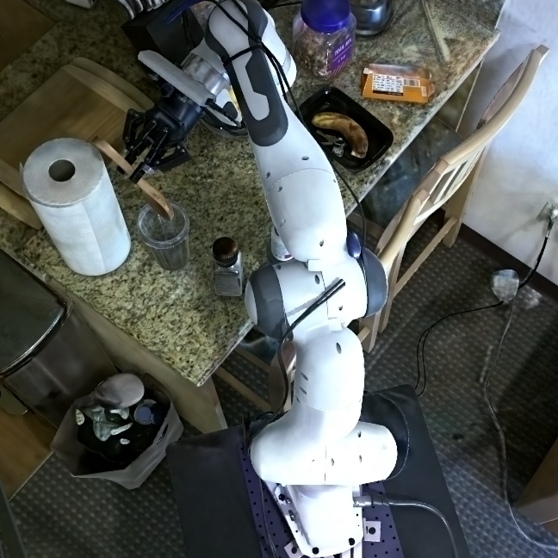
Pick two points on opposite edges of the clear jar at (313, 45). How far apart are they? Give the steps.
True span ≈ 14.7 cm
Edges: (292, 45), (352, 47)
Span in the image = √((352 - 292)² + (47 - 45)²) = 60 px
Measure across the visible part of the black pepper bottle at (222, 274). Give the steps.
True span ≈ 6.2 cm
Edges: (212, 275), (242, 273)
Span in the image = √((242 - 212)² + (275 - 273)²) = 30 px
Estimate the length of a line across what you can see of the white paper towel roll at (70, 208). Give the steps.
True span ≈ 14.6 cm
Edges: (40, 220), (115, 193)
Span in the image = √((115 - 40)² + (220 - 193)²) = 80 px
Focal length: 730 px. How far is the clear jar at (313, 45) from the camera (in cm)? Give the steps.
Distance = focal length × true span / span in the image = 730 × 14.7 / 60 = 178.8 cm
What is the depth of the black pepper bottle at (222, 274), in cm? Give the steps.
Distance = focal length × true span / span in the image = 730 × 6.2 / 30 = 150.9 cm
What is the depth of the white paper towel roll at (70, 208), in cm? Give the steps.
Distance = focal length × true span / span in the image = 730 × 14.6 / 80 = 133.2 cm
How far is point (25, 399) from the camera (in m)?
1.98
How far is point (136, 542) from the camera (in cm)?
228.7
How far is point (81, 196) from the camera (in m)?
1.32
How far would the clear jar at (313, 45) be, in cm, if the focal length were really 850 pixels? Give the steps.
Distance = focal length × true span / span in the image = 850 × 14.7 / 60 = 208.2 cm
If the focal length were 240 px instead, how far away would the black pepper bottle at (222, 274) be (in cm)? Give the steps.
Distance = focal length × true span / span in the image = 240 × 6.2 / 30 = 49.6 cm
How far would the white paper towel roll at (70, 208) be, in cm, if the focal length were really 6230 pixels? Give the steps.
Distance = focal length × true span / span in the image = 6230 × 14.6 / 80 = 1137.0 cm
